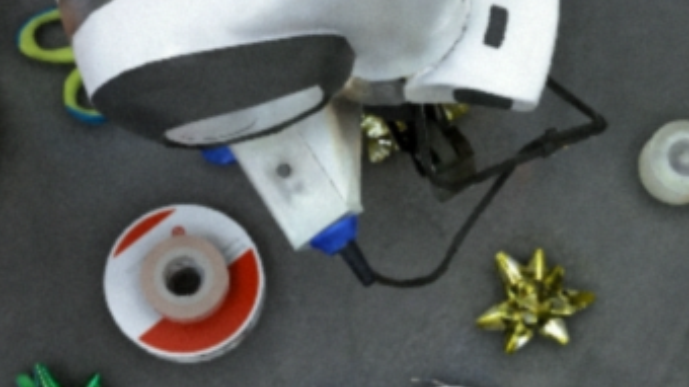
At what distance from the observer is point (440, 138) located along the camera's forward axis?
0.67 metres

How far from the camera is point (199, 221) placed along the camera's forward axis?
30.49 inches

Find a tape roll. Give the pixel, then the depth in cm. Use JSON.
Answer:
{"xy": [215, 262], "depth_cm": 74.7}

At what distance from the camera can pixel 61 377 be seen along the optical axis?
30.37 inches

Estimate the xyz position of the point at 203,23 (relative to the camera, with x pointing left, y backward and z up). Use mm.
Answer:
(54, -470, 66)

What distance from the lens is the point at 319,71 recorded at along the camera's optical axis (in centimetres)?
49.1

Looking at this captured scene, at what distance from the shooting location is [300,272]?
0.79m

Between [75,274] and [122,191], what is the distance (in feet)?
0.21

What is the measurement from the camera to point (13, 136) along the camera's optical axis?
81.2cm

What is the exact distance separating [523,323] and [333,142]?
0.785ft

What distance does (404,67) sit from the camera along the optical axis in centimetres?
55.4

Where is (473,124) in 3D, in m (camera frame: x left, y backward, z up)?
(-0.090, -0.826, 0.048)

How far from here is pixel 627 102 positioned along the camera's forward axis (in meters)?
0.83

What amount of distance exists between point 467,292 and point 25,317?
11.35 inches

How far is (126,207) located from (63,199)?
0.04 m
